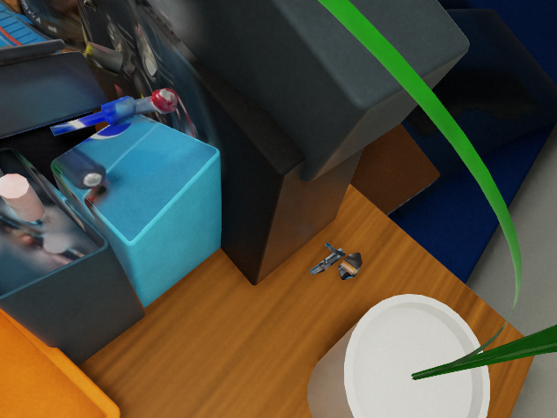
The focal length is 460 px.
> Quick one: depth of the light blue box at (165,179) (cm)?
The depth of the light blue box at (165,179) is 25.8 centimetres.
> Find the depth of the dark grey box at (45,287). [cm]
In camera coordinates, the dark grey box at (45,287) has a depth of 23.5 centimetres.
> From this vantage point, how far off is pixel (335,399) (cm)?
Pixel (335,399) sits 26.2 centimetres from the camera.
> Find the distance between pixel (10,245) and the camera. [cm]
The range from the camera to pixel (10,245) is 25.8 centimetres.
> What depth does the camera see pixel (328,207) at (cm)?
From where the picture was taken, pixel (328,207) is about 35.2 centimetres away.
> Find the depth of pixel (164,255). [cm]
Pixel (164,255) is at a depth of 28.9 centimetres.
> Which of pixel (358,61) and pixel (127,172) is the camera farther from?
For pixel (358,61) versus pixel (127,172), the deeper object is pixel (127,172).
